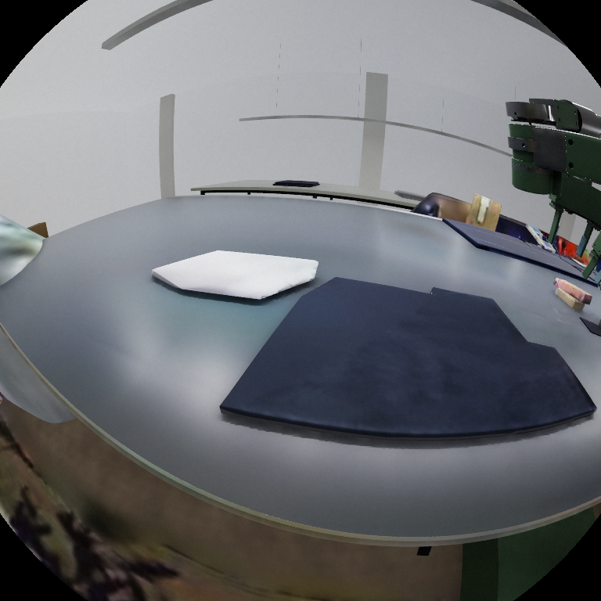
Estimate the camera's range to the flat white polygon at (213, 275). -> Approximately 39.7 centimeters
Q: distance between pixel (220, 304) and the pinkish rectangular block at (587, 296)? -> Approximately 93.0 centimeters
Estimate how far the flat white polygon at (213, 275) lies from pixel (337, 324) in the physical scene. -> Approximately 21.7 centimeters
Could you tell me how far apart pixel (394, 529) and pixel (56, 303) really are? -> Approximately 60.6 centimeters
